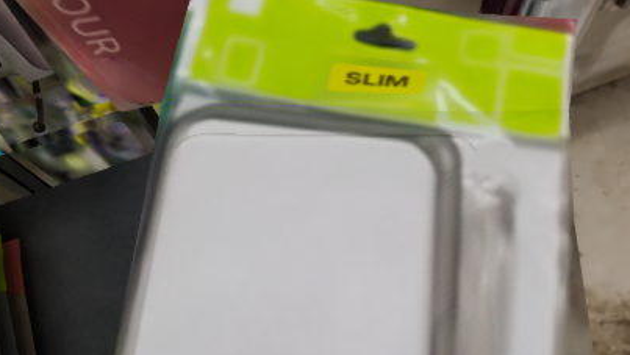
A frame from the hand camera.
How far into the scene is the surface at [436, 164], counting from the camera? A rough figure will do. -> approximately 13 centimeters
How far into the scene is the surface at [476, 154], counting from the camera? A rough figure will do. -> approximately 13 centimeters
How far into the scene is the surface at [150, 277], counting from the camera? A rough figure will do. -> approximately 12 centimeters
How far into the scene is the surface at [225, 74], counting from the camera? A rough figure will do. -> approximately 14 centimeters
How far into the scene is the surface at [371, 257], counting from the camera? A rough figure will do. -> approximately 12 centimeters
